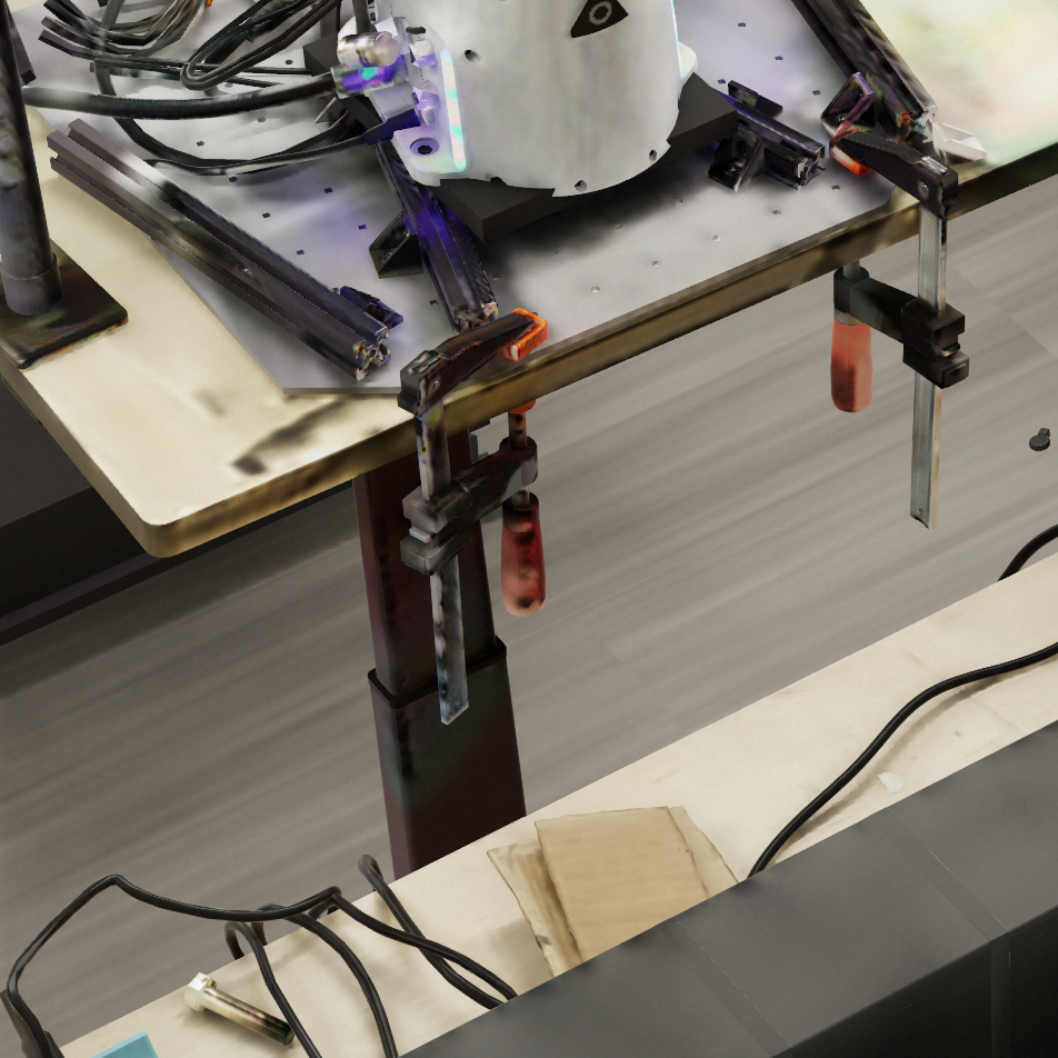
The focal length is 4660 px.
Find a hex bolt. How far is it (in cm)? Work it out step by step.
Location: (205, 997)
Opposite edges: (186, 985), (293, 1039)
Apparent size = √((293 - 186)² + (1039 - 985)²) = 120 px
Real size ≈ 5.7 cm
Distance from the camera = focal length × real size / apparent size = 4660 × 5.7 / 120 = 221.3 cm
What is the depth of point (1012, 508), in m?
3.815
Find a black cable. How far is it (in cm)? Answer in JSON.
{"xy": [780, 840], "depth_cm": 224.3}
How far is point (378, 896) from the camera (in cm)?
223.4
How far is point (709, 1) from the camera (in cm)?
280.7
